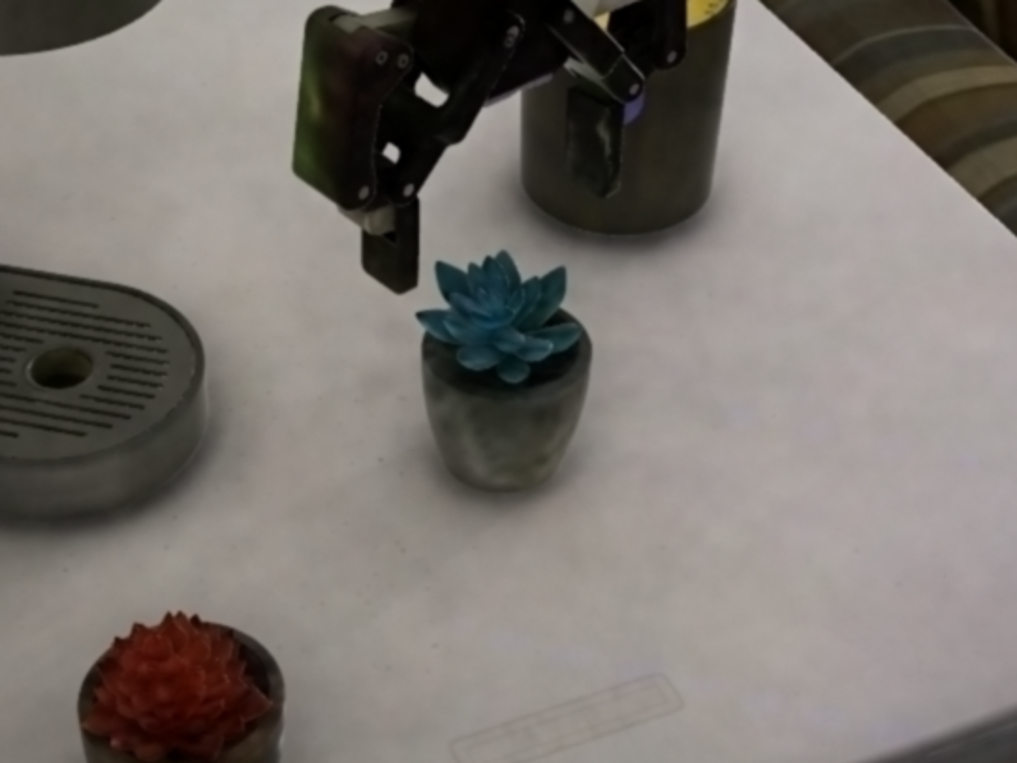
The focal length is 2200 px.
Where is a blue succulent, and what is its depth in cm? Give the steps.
Position in the image: (485, 389)
Endpoints: (496, 254), (519, 492)
Size in the image = sqrt((519 - 496)**2 + (492 - 254)**2) = 239 px
Real size ~ 8.8 cm
Distance = focal length * real size / size in the image = 2200 * 8.8 / 239 = 81.0 cm
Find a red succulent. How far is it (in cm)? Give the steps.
Position in the image: (205, 754)
Endpoints: (78, 729), (285, 729)
Size in the image = 285 - 78 = 207 px
Real size ~ 6.0 cm
Distance = focal length * real size / size in the image = 2200 * 6.0 / 207 = 63.8 cm
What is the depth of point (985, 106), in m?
1.113
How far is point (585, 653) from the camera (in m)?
0.741
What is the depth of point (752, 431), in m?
0.836
